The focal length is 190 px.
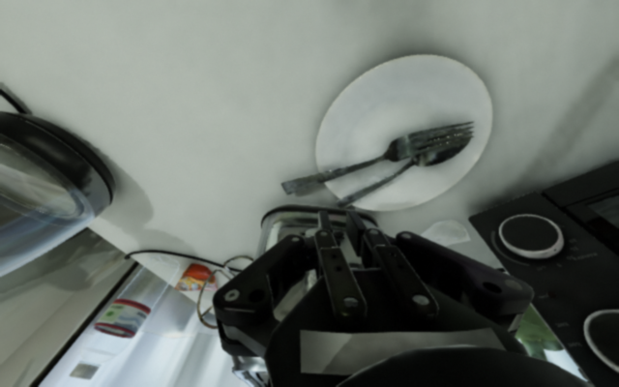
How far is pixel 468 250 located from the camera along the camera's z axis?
318mm

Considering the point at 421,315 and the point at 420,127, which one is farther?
the point at 420,127

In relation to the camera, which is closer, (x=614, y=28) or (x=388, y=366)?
(x=388, y=366)

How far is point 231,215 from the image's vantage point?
31.9 cm

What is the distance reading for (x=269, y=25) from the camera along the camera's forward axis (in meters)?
0.163

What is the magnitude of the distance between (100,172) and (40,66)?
121 millimetres

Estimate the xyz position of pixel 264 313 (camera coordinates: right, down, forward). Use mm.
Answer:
(-17, 46, 72)

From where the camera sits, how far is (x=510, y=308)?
0.244 feet

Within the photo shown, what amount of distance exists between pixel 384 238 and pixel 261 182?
196 mm

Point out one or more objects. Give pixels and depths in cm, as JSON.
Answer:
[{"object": "silver fork", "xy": [397, 149], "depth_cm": 20.7}, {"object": "silver spoon", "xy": [421, 158], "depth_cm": 21.7}, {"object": "clear water bottle", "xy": [117, 330], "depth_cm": 31.4}, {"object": "orange bag", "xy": [186, 282], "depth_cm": 45.1}]

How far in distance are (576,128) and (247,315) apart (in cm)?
33.2

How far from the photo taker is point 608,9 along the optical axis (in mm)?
139

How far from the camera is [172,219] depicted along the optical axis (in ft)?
1.116

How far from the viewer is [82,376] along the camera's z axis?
0.280m

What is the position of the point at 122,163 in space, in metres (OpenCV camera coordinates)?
(-0.268, -0.042, 0.272)

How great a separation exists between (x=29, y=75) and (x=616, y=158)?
0.640 meters

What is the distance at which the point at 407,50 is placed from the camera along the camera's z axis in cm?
16.5
